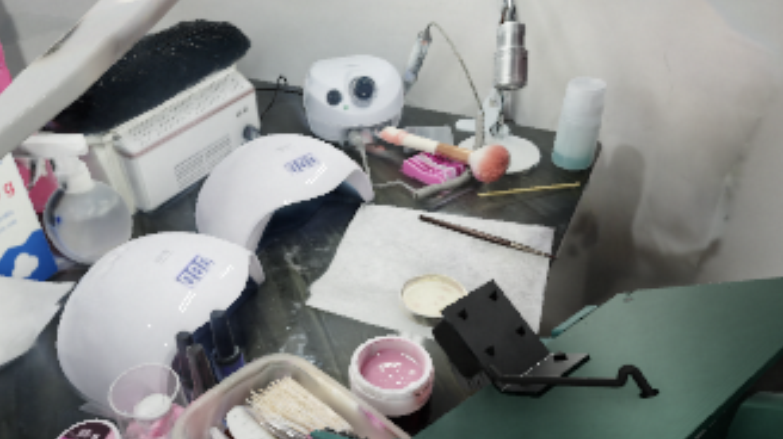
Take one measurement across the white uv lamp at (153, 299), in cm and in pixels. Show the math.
True size ≈ 17.3 cm
Edges: (74, 386), (212, 236)
Size in pixels = √((212 − 74)² + (386 − 236)²) = 204 px
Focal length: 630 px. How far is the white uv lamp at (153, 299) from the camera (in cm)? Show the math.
Distance = focal length × true size ÷ size in pixels = 630 × 17.3 ÷ 204 = 53.4 cm
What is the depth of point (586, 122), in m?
0.735
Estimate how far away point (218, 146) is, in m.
0.794
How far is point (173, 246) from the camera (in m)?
0.542
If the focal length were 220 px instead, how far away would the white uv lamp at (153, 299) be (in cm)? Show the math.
Distance = focal length × true size ÷ size in pixels = 220 × 17.3 ÷ 204 = 18.7 cm
